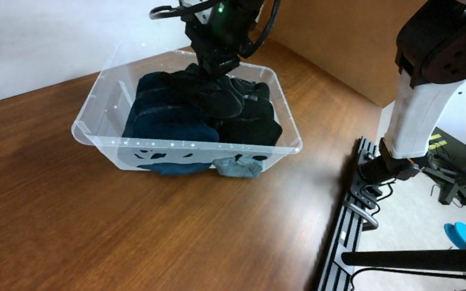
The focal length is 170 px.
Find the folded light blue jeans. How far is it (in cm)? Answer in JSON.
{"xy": [226, 168], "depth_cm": 36.8}
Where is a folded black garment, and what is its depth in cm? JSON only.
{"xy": [202, 94], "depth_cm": 26.0}
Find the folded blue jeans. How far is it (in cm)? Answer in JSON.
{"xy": [181, 168], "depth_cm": 34.6}
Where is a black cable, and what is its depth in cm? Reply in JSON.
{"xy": [389, 270], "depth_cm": 26.9}
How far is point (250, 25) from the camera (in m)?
0.22
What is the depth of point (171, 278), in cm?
27.8
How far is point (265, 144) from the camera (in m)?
0.36
